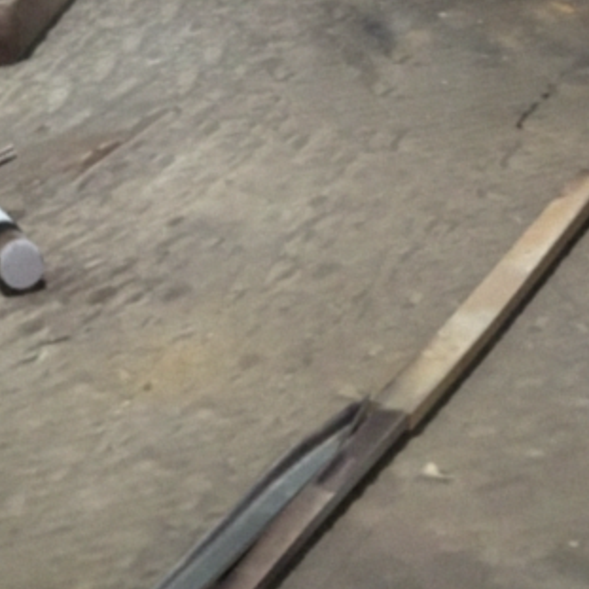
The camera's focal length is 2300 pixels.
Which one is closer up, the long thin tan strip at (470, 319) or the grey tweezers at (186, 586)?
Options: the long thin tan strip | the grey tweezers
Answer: the grey tweezers
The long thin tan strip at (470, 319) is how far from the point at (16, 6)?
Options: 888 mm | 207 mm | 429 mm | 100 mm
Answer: 207 mm
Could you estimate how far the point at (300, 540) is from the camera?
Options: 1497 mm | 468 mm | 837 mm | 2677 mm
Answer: 468 mm
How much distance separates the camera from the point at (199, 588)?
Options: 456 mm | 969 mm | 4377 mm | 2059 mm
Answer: 456 mm
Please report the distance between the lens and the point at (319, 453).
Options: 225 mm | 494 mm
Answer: 494 mm
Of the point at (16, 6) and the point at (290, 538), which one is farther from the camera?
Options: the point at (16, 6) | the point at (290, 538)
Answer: the point at (16, 6)
